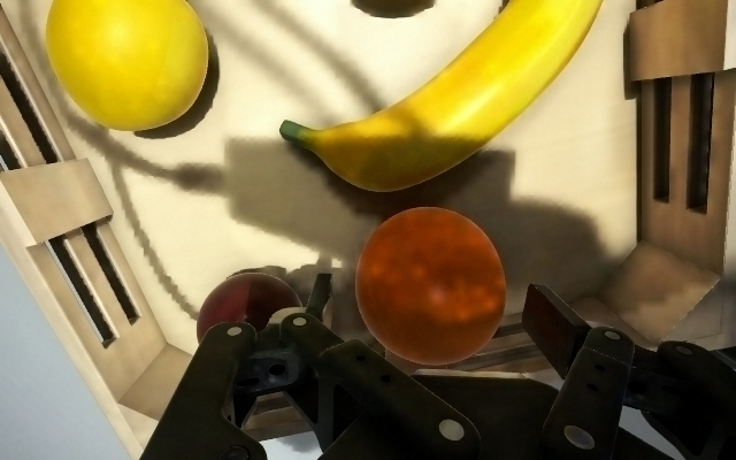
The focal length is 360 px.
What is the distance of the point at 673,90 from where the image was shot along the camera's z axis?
6.24 inches

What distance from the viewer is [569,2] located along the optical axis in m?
0.14

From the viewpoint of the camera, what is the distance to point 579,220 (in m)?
0.20

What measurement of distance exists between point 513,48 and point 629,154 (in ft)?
0.32

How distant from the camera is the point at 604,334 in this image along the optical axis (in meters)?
0.11

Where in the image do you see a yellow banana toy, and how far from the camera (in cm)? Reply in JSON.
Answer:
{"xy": [443, 139], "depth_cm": 14.8}

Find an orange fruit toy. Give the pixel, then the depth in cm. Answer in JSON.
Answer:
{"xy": [400, 278], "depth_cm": 14.0}

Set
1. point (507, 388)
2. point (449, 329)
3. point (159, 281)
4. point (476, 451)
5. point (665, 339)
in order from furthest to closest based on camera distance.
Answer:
1. point (159, 281)
2. point (665, 339)
3. point (449, 329)
4. point (507, 388)
5. point (476, 451)

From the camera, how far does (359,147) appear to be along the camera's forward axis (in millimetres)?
156

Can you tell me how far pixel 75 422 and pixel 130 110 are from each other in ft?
0.76

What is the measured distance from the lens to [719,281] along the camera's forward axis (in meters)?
0.16

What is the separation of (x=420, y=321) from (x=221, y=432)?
8.4cm

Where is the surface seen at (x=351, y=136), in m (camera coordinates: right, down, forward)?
(-0.007, -0.042, 0.159)

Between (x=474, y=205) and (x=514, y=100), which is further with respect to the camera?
(x=474, y=205)

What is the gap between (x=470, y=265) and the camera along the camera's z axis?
0.14m

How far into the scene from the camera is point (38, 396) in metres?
0.23

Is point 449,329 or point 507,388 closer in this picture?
point 507,388

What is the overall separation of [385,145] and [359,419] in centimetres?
10.6

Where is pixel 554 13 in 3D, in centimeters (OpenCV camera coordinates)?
(7.1, -8.3, 13.7)
